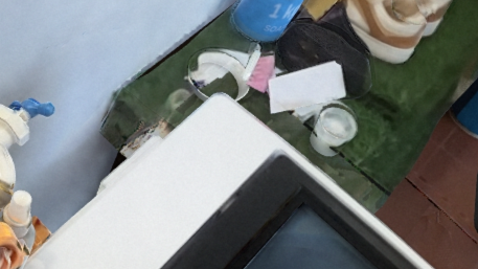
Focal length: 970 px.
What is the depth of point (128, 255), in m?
0.915
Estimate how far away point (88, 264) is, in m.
0.900
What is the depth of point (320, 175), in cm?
102.8
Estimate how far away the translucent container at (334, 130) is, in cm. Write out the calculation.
Actual span ≈ 7.4 cm
Edge pixels: (322, 154), (345, 110)
Span in the image = √((345 - 322)² + (154 - 110)²) = 50 px
Distance from the camera = focal length · actual span / span in the image = 970 · 7.4 / 50 = 143.6 cm
